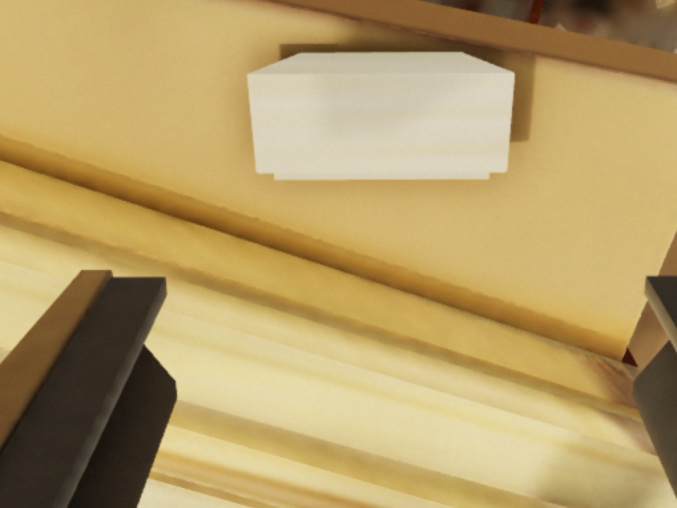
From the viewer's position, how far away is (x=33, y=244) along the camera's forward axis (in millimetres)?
192

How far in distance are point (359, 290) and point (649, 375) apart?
85 mm

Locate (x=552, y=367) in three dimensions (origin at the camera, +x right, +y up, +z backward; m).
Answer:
(0.047, -0.025, -0.215)

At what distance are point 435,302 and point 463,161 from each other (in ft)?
0.138

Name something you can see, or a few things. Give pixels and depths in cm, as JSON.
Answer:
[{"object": "small light wood offcut", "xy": [415, 109], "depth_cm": 18.1}]

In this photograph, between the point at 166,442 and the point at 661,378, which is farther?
the point at 166,442

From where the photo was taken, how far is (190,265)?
0.197 metres

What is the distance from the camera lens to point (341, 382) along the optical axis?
20.0 cm

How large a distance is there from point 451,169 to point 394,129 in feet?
0.046

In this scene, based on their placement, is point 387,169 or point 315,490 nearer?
point 387,169

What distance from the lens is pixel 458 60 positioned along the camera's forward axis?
18.1 cm

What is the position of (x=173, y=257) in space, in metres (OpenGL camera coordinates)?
(-0.033, -0.001, -0.197)

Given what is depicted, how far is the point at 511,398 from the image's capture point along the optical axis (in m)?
0.207

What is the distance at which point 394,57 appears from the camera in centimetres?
18.2

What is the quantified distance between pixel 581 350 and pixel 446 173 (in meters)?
0.061

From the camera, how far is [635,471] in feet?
0.696

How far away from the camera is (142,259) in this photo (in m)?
0.196

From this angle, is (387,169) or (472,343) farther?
(472,343)
